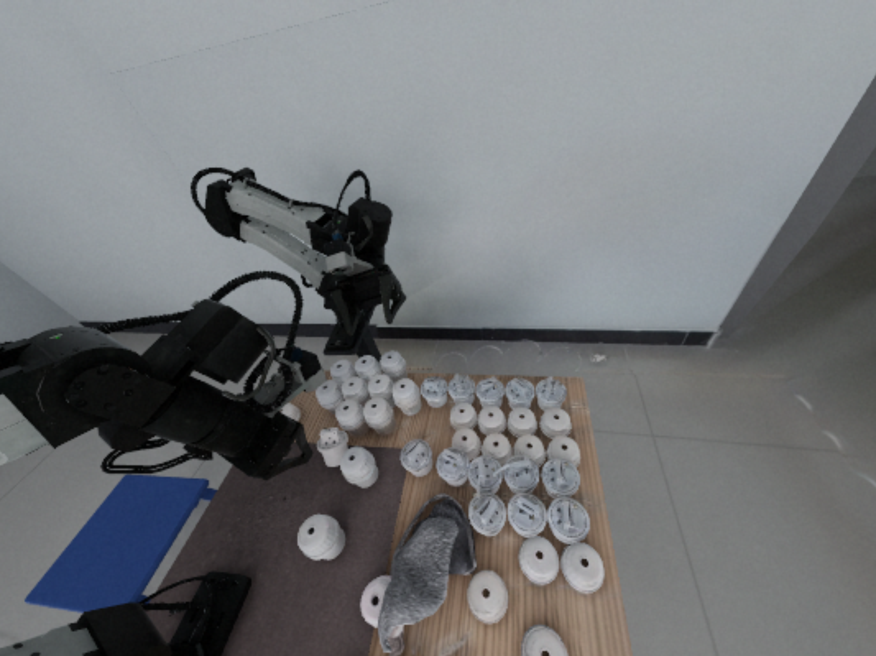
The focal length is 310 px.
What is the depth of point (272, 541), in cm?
46.1
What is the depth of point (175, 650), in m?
0.344
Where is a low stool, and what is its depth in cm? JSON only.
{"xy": [127, 556], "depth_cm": 72.1}
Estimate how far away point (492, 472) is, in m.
0.443
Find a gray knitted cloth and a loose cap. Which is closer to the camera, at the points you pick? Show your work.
Gray knitted cloth: pixel (449, 525), depth: about 40.8 cm
Loose cap: pixel (577, 574), depth: about 35.8 cm
Comparison: 35.8 < 40.8
Answer: loose cap
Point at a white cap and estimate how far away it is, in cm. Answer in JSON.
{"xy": [372, 617], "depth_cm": 35.7}
